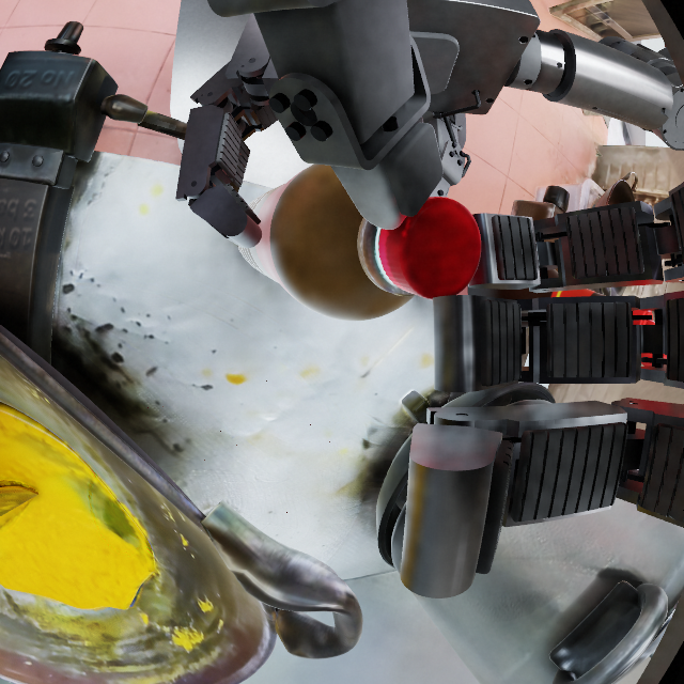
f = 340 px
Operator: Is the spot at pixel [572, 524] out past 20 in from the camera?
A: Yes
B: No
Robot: B: No
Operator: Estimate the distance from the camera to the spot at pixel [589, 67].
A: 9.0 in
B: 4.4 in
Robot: B: 4.4 in
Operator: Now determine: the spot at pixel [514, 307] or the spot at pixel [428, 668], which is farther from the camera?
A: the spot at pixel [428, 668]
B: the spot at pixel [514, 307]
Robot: A: the spot at pixel [428, 668]
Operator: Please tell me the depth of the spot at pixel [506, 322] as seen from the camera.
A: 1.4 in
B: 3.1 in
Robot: B: 3.1 in
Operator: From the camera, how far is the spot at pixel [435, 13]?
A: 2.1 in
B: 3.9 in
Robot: B: 3.9 in
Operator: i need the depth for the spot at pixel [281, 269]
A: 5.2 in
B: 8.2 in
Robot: A: 5.2 in
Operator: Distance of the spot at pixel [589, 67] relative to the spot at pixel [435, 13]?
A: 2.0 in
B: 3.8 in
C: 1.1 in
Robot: B: 3.8 in
